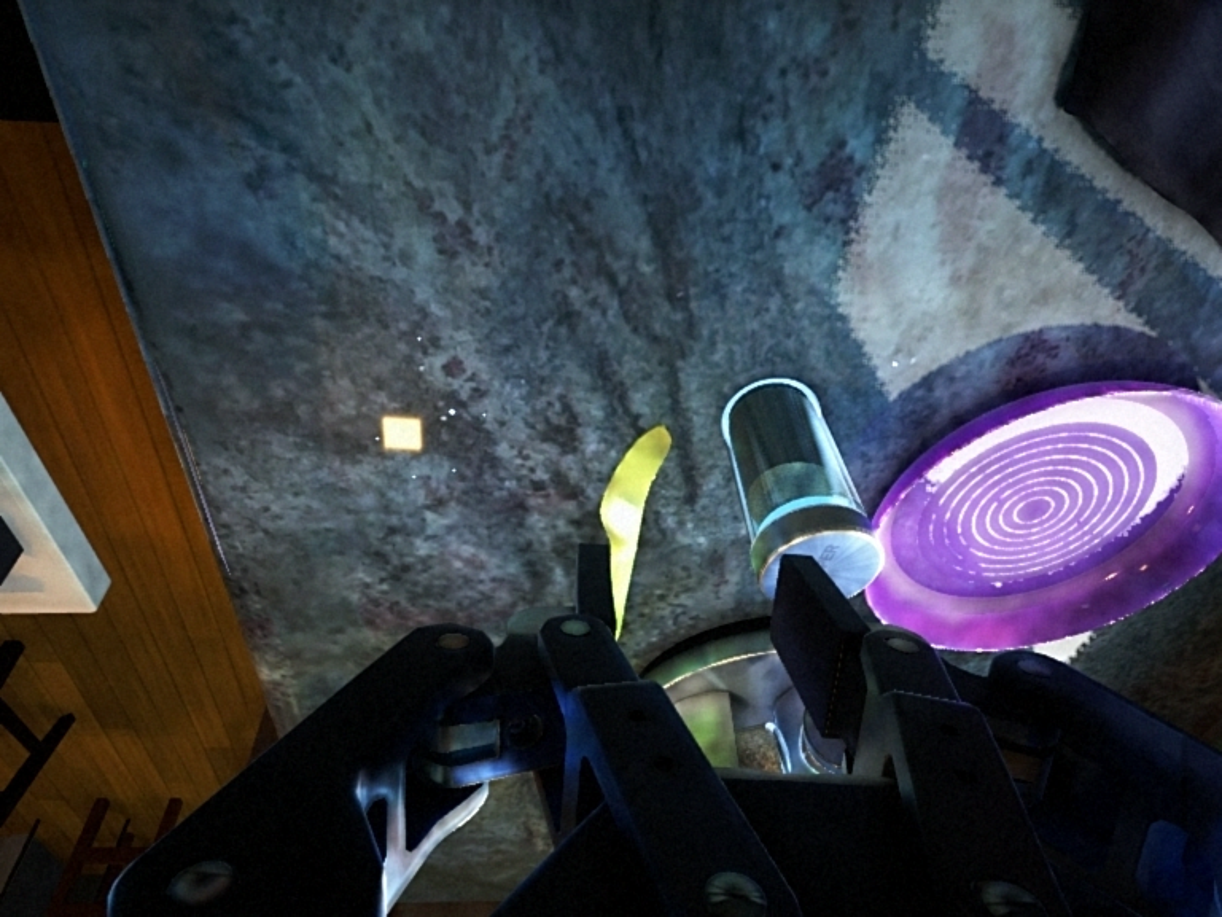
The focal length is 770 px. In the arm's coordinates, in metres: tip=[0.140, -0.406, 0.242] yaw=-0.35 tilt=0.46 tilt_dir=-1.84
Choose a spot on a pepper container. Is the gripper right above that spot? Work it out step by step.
Pepper container: pixel (786, 476)
Spot straight below the gripper: (636, 251)
Offset right in the image ≈ 0.057 m
Offset up in the image ≈ -0.053 m
Image right, in the arm's axes = (cos(yaw), sin(yaw)) = (cos(-0.35), sin(-0.35)) = (0.939, -0.343)
Image up, in the arm's axes = (-sin(yaw), cos(yaw)) = (0.343, 0.939)
Move = offset right × image right + offset up × image up = 0.057 × (0.939, -0.343) + (-0.053) × (0.343, 0.939) = (0.035, -0.069) m
New position = tip + move = (0.140, -0.406) + (0.035, -0.069) = (0.175, -0.475) m
Length of the move = √(0.035² + (-0.069)²) = 0.077 m
Lined up (within 0.02 m)? 0.077 ≥ 0.02, so no
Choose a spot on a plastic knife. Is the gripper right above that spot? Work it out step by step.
Plastic knife: pixel (646, 449)
Spot straight below the gripper: (636, 251)
Offset right in the image ≈ 0.016 m
Offset up in the image ≈ -0.095 m
Image right, in the arm's axes = (cos(yaw), sin(yaw)) = (cos(-0.35), sin(-0.35)) = (0.939, -0.343)
Image up, in the arm's axes = (-sin(yaw), cos(yaw)) = (0.343, 0.939)
Move = offset right × image right + offset up × image up = 0.016 × (0.939, -0.343) + (-0.095) × (0.343, 0.939) = (-0.018, -0.095) m
New position = tip + move = (0.140, -0.406) + (-0.018, -0.095) = (0.122, -0.501) m
Length of the move = √((-0.018)² + (-0.095)²) = 0.097 m
Lined up (within 0.02 m)? 0.097 ≥ 0.02, so no
